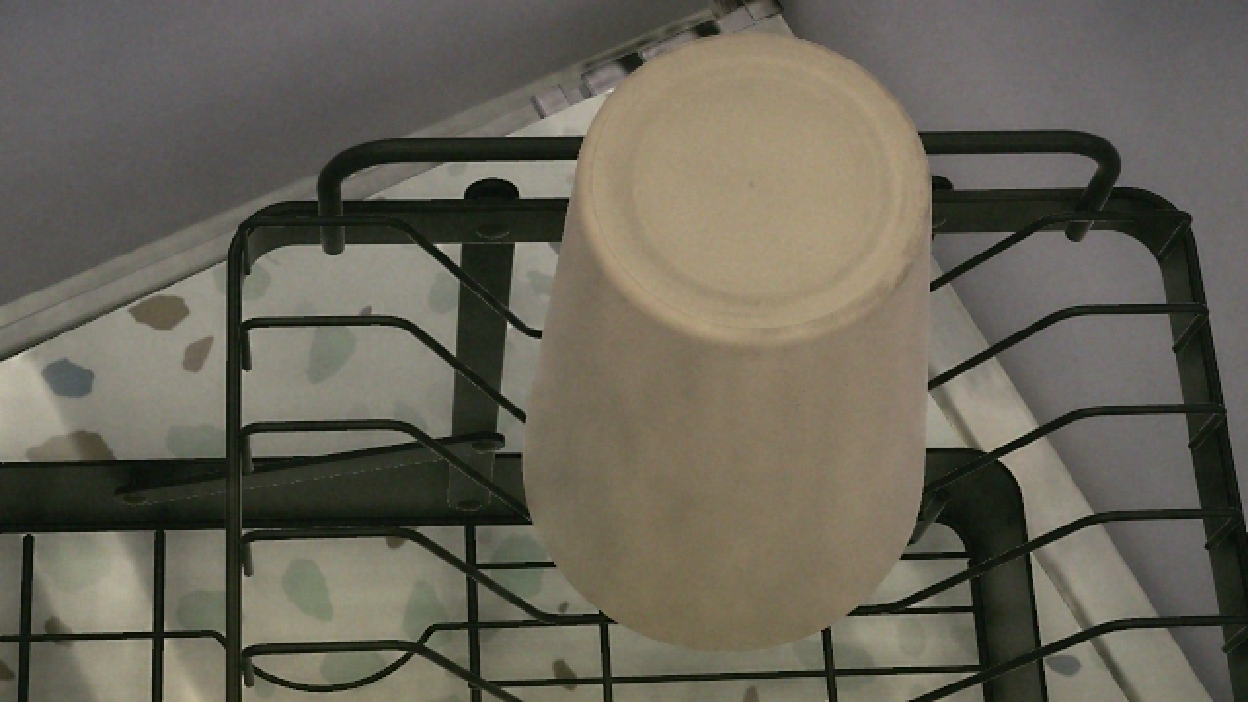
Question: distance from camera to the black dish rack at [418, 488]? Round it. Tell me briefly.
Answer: 0.70 m, roughly.

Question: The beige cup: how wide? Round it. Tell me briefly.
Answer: About 0.07 m, judging by the image.

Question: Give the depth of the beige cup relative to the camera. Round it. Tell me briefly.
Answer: Roughly 0.43 m.

